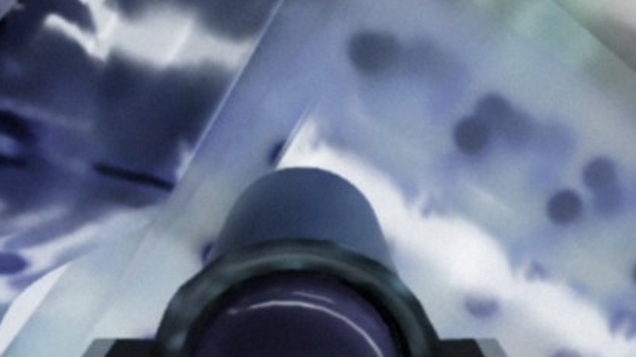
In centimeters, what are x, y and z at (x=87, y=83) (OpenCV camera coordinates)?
(-8.0, -3.3, 20.4)

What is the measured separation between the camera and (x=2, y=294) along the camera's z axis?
9.43 inches

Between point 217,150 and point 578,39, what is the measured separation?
14.0 cm

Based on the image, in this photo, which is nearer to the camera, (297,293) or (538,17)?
(297,293)

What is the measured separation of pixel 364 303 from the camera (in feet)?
0.425

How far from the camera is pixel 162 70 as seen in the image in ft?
0.688

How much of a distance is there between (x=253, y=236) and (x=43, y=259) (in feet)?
0.434

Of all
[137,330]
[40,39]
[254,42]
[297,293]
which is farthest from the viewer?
[137,330]

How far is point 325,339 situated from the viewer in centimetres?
12.6

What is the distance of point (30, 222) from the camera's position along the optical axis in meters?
0.222

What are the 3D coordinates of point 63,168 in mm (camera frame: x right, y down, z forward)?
(-92, -4, 213)

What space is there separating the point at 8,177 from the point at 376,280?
151mm

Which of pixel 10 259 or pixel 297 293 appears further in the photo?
pixel 10 259

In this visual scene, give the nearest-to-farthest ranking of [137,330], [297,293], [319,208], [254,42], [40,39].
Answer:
[297,293]
[319,208]
[40,39]
[254,42]
[137,330]

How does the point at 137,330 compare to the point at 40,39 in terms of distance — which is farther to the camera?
the point at 137,330

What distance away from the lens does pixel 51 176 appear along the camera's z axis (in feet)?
0.700

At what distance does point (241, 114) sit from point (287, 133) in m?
0.019

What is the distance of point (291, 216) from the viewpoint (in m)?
0.154

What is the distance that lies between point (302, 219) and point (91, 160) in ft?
0.335

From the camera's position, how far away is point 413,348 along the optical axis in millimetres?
131

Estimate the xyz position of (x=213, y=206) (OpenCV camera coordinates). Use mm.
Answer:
(-41, 11, 231)

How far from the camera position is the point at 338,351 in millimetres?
127
